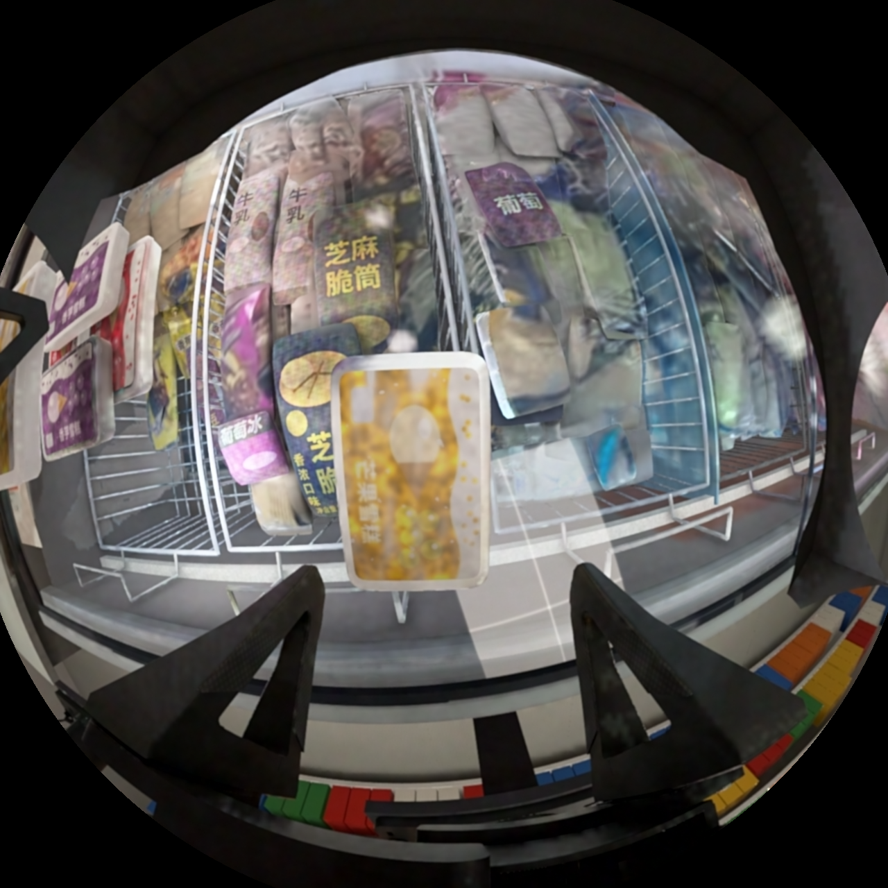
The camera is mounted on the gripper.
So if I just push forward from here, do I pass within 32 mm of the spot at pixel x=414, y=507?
Yes
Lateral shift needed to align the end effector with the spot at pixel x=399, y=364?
18 mm to the left, approximately.
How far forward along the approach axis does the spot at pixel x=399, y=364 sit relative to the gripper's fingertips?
Roughly 54 mm.
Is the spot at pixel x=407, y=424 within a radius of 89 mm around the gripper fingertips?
Yes
